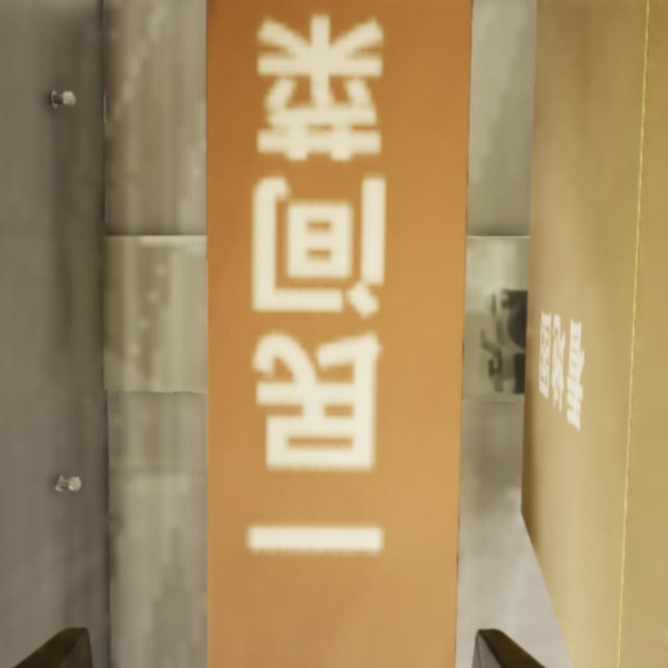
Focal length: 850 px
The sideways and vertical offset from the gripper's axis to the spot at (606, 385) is 2.3 in right and 0.6 in up.
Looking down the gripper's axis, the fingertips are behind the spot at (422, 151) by 1.8 in.
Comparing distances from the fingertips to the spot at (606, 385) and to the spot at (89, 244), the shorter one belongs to the spot at (606, 385).
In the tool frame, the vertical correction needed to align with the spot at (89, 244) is 0.8 in down.
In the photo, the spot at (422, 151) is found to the right of the gripper.
